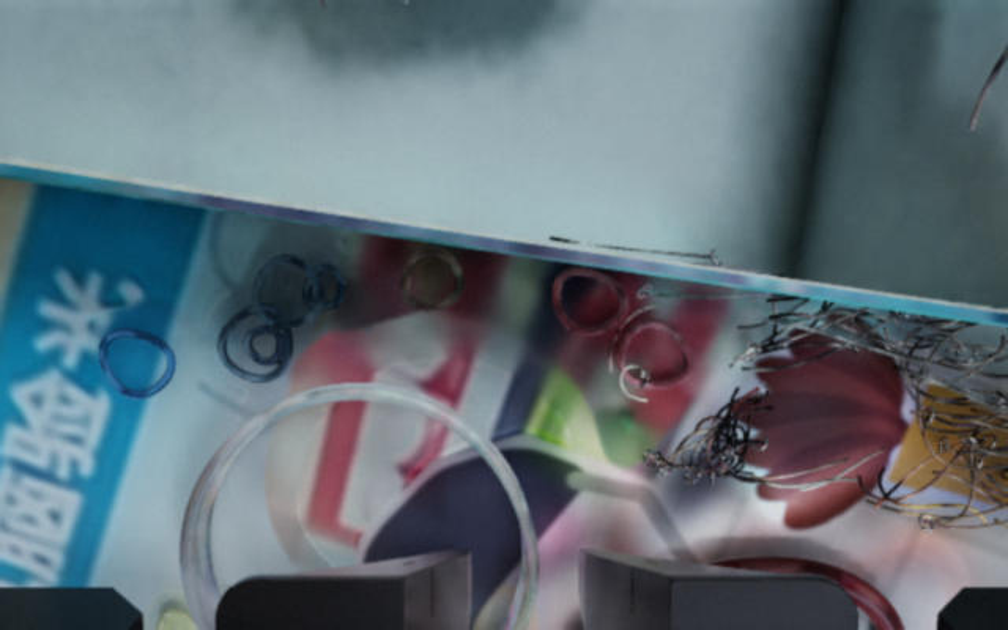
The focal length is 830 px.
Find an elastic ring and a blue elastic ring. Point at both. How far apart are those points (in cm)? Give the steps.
Elastic ring: at (408, 298), depth ~ 19.9 cm
Blue elastic ring: at (120, 389), depth ~ 20.2 cm
Difference across the image ~ 7.4 cm
Depth difference = 20.2 - 19.9 = 0.3 cm
Distance = sqrt(difference across the image**2 + depth difference**2) = sqrt(7.4**2 + 0.3**2) = 7.4 cm
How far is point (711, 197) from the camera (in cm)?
19.5
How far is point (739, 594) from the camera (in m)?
0.125
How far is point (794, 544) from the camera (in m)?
0.209
